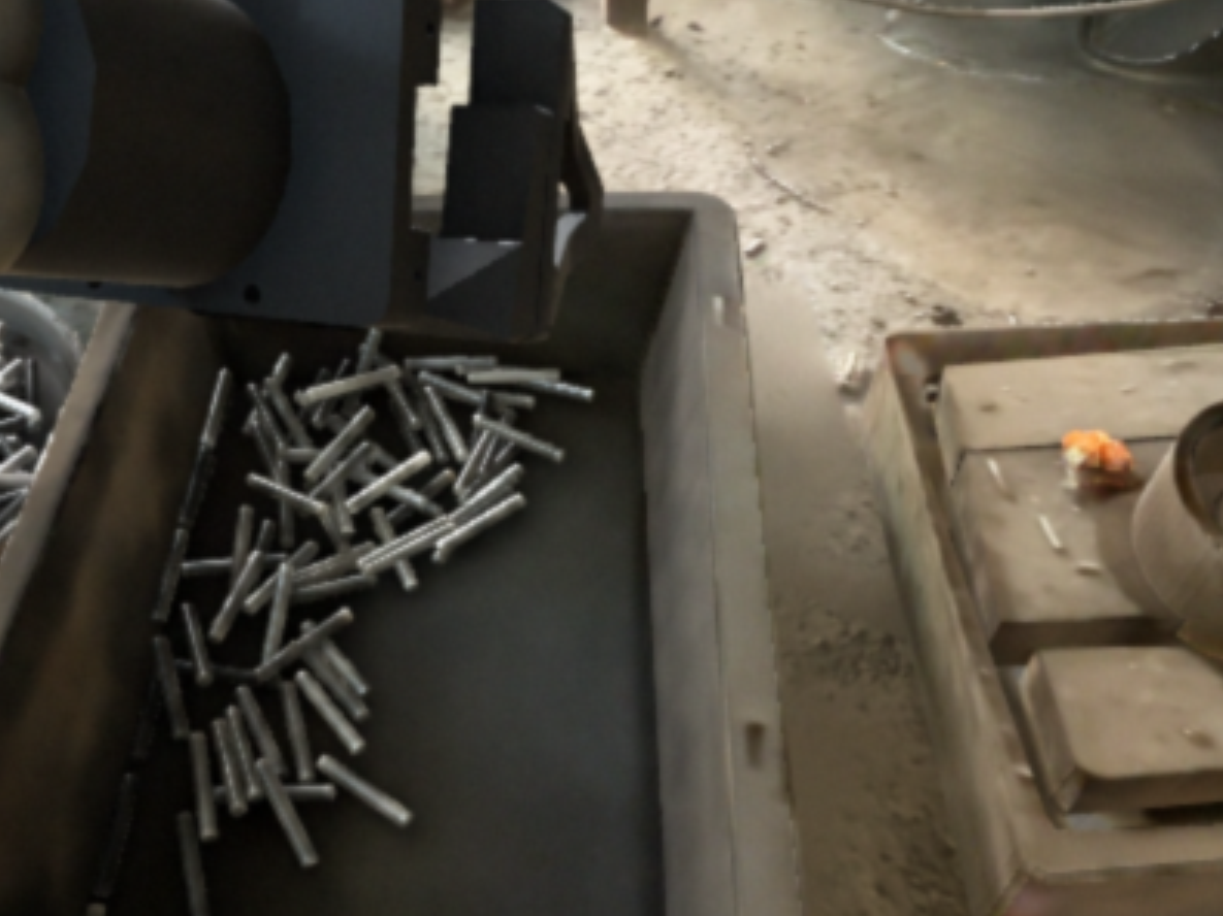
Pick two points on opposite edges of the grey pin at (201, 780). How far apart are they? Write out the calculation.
Actual size ~ 5.3 cm
Edges: (196, 733), (209, 841)
Size in the image = sqrt((209 - 196)**2 + (841 - 733)**2) = 109 px
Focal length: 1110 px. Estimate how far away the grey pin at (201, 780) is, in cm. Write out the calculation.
Depth = focal length * actual size / size in the image = 1110 * 5.3 / 109 = 54.0 cm
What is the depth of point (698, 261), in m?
0.56
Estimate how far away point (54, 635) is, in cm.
45.8
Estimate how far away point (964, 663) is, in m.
0.49
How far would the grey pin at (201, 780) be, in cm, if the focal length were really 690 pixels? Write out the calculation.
Depth = focal length * actual size / size in the image = 690 * 5.3 / 109 = 33.6 cm
